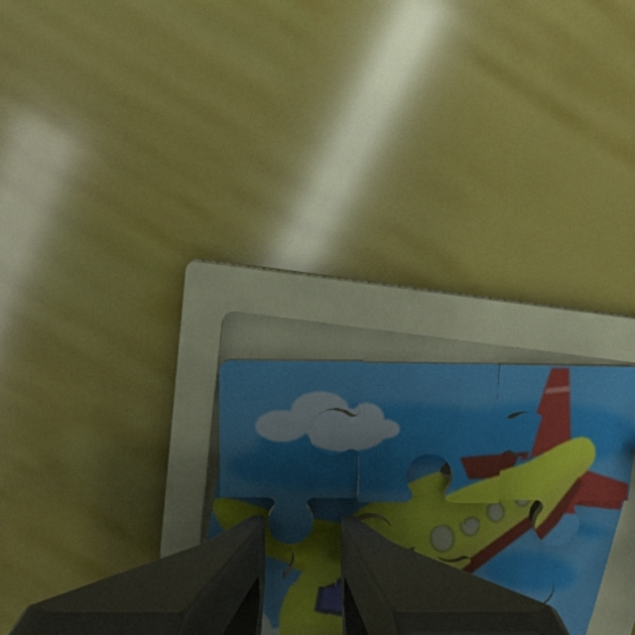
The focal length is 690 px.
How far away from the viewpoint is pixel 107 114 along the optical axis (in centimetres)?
13.5

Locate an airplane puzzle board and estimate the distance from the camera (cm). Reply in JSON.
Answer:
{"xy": [460, 326], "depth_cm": 14.1}

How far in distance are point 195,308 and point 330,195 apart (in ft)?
0.117

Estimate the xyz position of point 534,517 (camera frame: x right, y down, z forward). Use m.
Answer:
(0.047, 0.044, 0.151)

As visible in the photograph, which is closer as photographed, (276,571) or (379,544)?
(379,544)

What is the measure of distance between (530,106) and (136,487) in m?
0.116

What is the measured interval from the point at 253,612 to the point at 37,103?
10.8cm

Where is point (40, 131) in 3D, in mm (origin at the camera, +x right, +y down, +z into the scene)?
(-55, -37, 136)

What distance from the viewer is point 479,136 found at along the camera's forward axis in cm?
13.7

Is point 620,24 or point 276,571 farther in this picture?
point 276,571

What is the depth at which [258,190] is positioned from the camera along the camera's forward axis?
5.47 inches

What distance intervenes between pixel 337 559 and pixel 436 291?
6.4 cm

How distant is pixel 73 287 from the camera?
0.144 m

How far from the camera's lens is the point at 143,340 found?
146 millimetres

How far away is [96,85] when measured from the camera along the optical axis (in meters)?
0.134

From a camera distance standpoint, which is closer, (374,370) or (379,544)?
(379,544)

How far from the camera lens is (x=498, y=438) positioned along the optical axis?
0.145 metres

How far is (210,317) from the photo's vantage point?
14.1 centimetres
